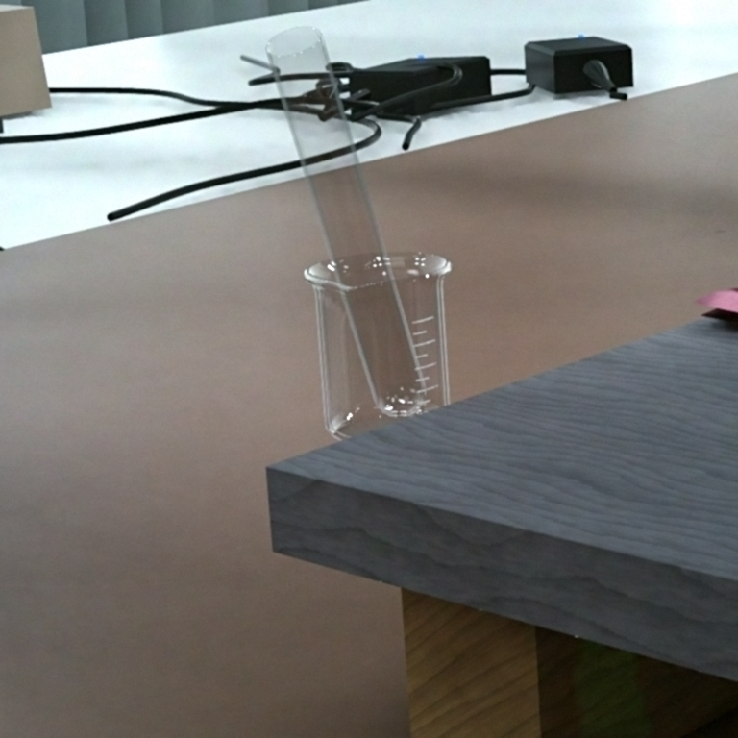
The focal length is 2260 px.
How far would I have to move to get from the surface at (656, 140) to the clear cylinder at (349, 195) in a straight line? A rough figure will do.
Estimated: 0.65 m.
Judging by depth only, is the surface at (215, 258) nearer to the viewer than the clear cylinder at (349, 195)? True or false?
false
How far back is the surface at (647, 102) relative to the surface at (212, 235), as seen by the camera? A rough figure will do.
Looks like 0.36 m.
